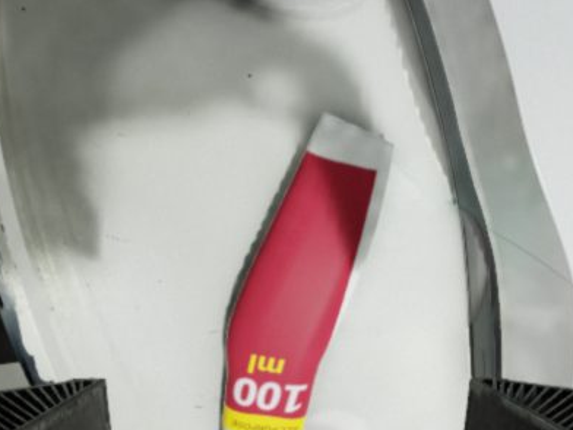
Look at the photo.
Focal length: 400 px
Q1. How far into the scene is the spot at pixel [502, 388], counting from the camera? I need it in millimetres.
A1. 89 millimetres

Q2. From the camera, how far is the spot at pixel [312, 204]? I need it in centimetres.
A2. 17.3 centimetres

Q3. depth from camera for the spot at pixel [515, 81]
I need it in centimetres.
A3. 11.0 centimetres

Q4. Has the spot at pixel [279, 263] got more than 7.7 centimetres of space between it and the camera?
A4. yes

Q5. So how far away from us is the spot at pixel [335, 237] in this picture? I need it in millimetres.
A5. 175 millimetres

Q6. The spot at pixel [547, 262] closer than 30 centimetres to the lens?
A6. yes

